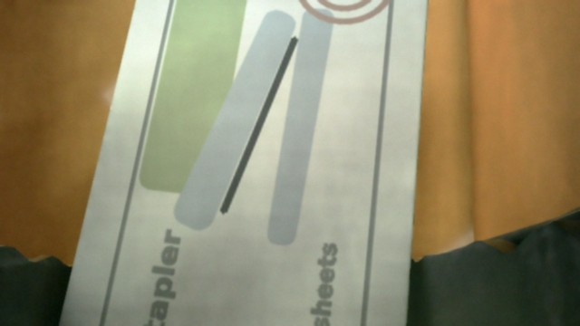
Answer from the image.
As far as I can tell, the surface at <50, 52> is 14 cm from the camera.
Relative to the camera, the surface at <314, 17> sits at a depth of 8 cm.
The camera sees the surface at <253, 50> at a depth of 8 cm.
In the real scene, the surface at <253, 50> and the surface at <32, 225> are separated by 10 cm, point to point.
The estimated depth of the surface at <294, 34> from the camera is 8 cm.
Weighing the surface at <483, 211> against the surface at <410, 234> for camera distance, the nearer is the surface at <410, 234>.
From the viewpoint of this photo, the surface at <32, 225> is 13 cm away.
The distance of the surface at <483, 211> from the surface at <294, 34> is about 7 cm.
